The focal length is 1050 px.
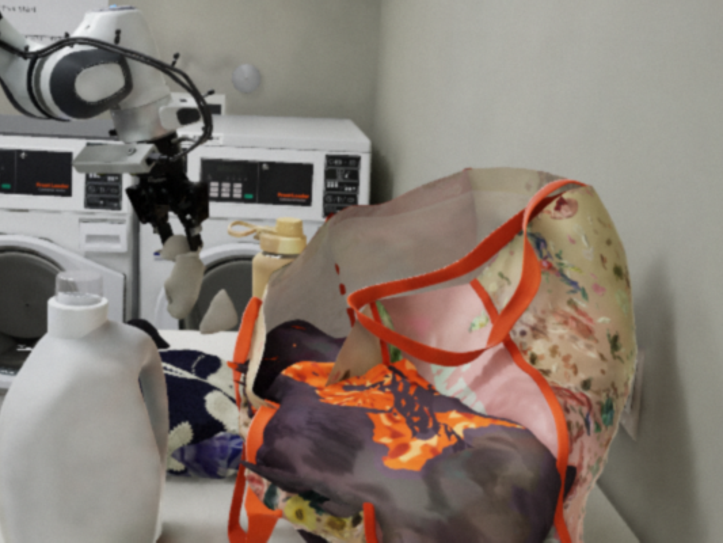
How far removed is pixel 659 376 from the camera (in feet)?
3.885

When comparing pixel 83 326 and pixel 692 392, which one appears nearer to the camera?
pixel 83 326

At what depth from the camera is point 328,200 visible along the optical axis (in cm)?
317.6

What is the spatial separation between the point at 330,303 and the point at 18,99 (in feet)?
1.703

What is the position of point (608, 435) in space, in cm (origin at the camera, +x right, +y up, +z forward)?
(24.5, -16.2, 104.1)

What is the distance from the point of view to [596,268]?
112.4 cm

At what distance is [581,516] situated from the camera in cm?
102.9

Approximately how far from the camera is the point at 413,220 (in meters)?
1.252

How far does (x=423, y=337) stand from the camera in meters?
1.148

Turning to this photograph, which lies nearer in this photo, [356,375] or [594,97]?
[356,375]

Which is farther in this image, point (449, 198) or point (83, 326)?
point (449, 198)

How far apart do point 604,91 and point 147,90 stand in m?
0.613

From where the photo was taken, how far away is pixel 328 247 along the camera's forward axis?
1.255m

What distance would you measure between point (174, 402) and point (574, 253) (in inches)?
20.52

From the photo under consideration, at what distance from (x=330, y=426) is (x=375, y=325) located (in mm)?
118

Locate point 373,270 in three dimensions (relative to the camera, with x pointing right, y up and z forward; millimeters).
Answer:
(15, 1, 1307)

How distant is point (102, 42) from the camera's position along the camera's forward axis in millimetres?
1275

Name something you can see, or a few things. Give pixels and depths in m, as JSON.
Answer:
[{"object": "white detergent bottle", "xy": [82, 401], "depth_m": 1.001}, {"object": "small grey cloth", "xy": [181, 291], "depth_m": 1.450}, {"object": "floral bag", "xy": [468, 287], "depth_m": 1.188}]
